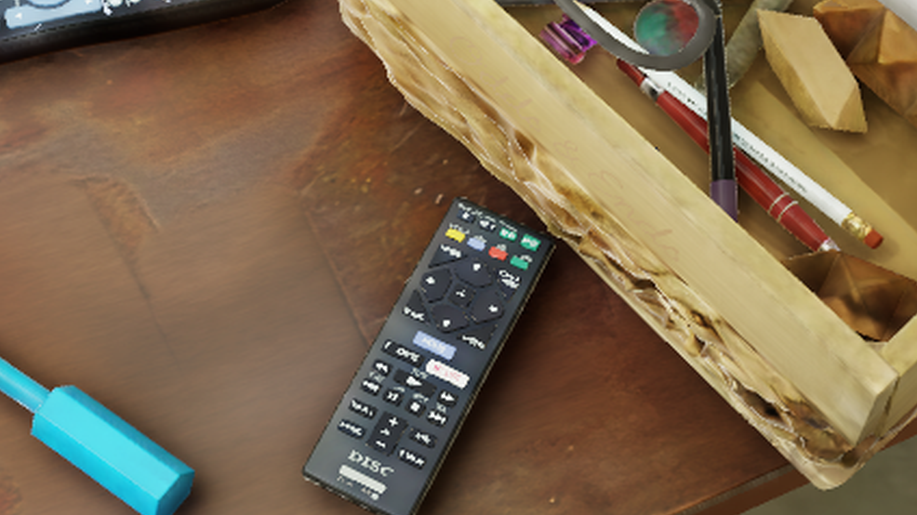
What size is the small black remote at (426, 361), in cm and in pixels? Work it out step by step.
True size ≈ 13.0 cm
Endpoints: (353, 503), (503, 214)
Apparent size = √((503 - 353)² + (503 - 214)²) = 326 px
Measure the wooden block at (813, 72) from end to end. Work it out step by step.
True size ≈ 6.1 cm
Endpoints: (774, 10), (850, 131)
Apparent size = √((850 - 774)² + (131 - 10)²) = 143 px
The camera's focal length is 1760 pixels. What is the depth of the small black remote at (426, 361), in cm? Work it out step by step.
Depth = focal length × true size / apparent size = 1760 × 13.0 / 326 = 70.2 cm
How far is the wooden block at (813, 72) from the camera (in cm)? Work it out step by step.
Depth = focal length × true size / apparent size = 1760 × 6.1 / 143 = 75.1 cm
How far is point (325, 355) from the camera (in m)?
0.697
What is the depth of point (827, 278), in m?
0.686
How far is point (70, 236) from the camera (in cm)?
72.2
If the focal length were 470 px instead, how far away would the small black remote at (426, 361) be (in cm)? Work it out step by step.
Depth = focal length × true size / apparent size = 470 × 13.0 / 326 = 18.7 cm
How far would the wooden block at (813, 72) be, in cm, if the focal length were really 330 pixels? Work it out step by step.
Depth = focal length × true size / apparent size = 330 × 6.1 / 143 = 14.1 cm
